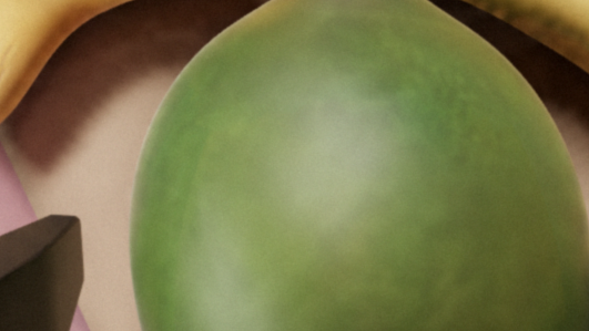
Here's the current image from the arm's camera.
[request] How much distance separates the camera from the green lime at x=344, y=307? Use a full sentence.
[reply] The green lime at x=344, y=307 is at a depth of 2.9 inches.
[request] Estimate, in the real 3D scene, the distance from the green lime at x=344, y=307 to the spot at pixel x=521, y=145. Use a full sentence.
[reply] The distance of the green lime at x=344, y=307 from the spot at pixel x=521, y=145 is about 1.0 inches.
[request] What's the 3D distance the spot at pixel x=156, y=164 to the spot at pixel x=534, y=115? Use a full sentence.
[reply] Going straight from the spot at pixel x=156, y=164 to the spot at pixel x=534, y=115 covers 1.6 inches.
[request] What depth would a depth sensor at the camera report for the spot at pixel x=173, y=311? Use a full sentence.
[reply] The spot at pixel x=173, y=311 lies at roughly 3.3 inches from the camera.
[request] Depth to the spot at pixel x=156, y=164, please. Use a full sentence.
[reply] The estimated depth of the spot at pixel x=156, y=164 from the camera is 3.4 inches.
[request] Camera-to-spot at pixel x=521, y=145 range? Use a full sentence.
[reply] The distance between the lens and the spot at pixel x=521, y=145 is 3.2 inches.
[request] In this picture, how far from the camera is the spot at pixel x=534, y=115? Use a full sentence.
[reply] The spot at pixel x=534, y=115 appears at a camera distance of 3.3 inches.
